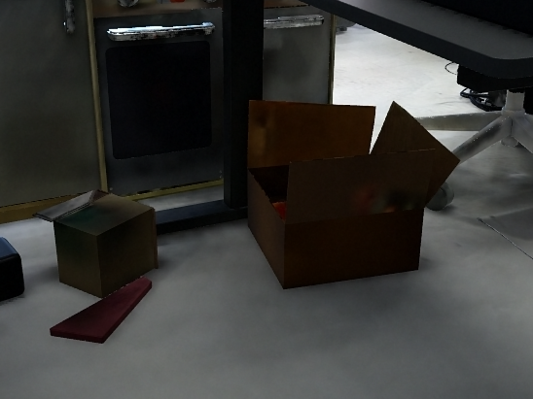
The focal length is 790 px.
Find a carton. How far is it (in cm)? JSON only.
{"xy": [347, 199], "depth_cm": 156.0}
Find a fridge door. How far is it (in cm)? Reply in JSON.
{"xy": [39, 157], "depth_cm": 178.1}
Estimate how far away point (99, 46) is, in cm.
175.9
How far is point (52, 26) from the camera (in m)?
1.691
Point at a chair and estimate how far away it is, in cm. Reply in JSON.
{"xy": [489, 126], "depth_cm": 208.2}
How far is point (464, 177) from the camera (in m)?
2.196
